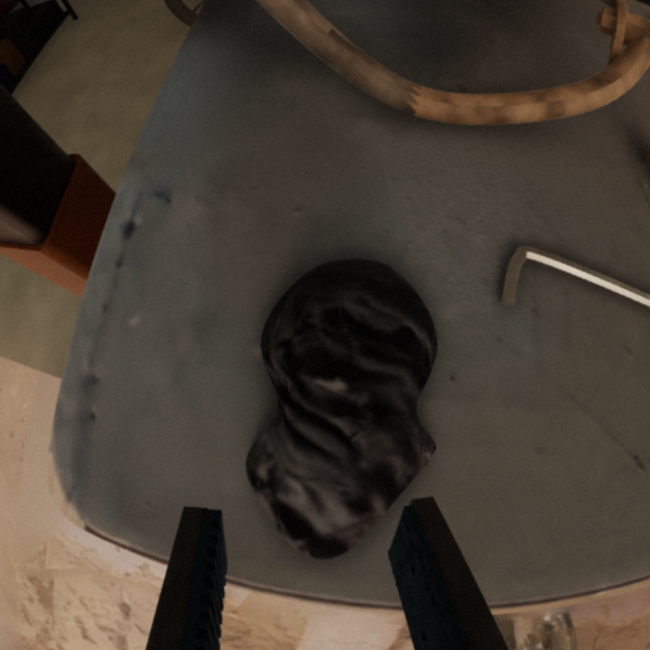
So how far away from us is the black rag located at (334,461) in this picture? Write numbers in words.
one hundred fifty-two millimetres
From where this photo was taken, how far away is the point at (279,516)? Write numbers in words.
one hundred sixty-one millimetres
Estimate the true distance between the point at (325,391) and the black rag located at (334,461). Write numbers in words.
thirty millimetres
Can you tell how far the point at (501,114) is from the camera? Write numbers in words.
one hundred ninety-six millimetres
How much distance separates the camera from the point at (290,0)? Write numbers in words.
one hundred forty-eight millimetres
How far away does the point at (320,314) sit from the point where this was shot? Write numbers in words.
one hundred sixty millimetres
